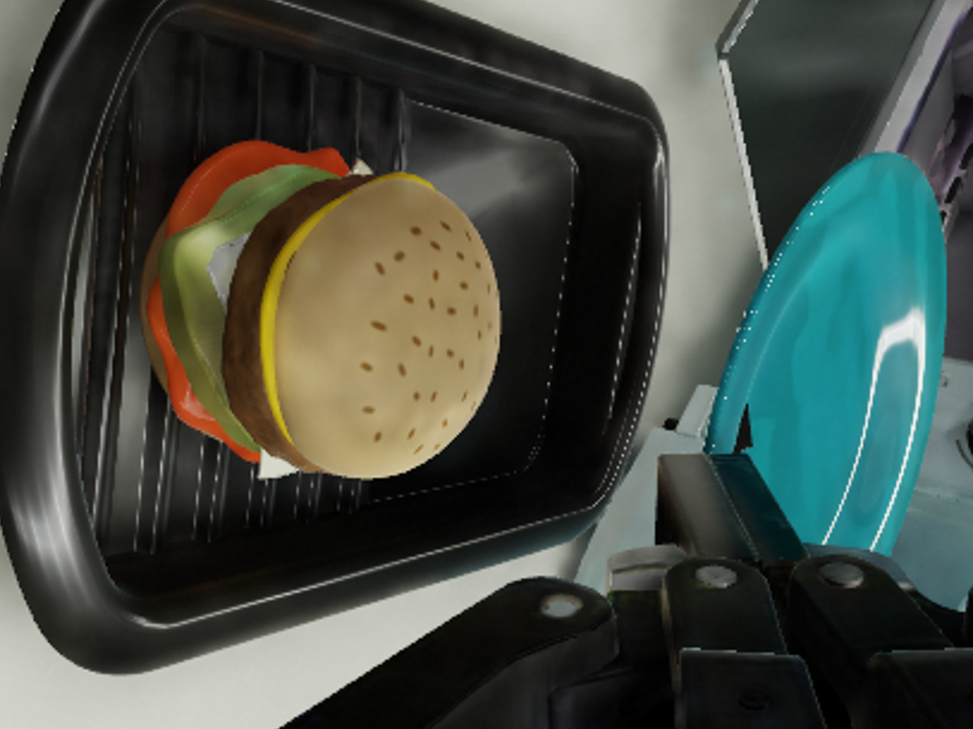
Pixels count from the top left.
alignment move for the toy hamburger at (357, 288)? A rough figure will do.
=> 2 in left, then 1 in up
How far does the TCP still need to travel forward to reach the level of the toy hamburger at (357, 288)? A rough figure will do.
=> 2 in
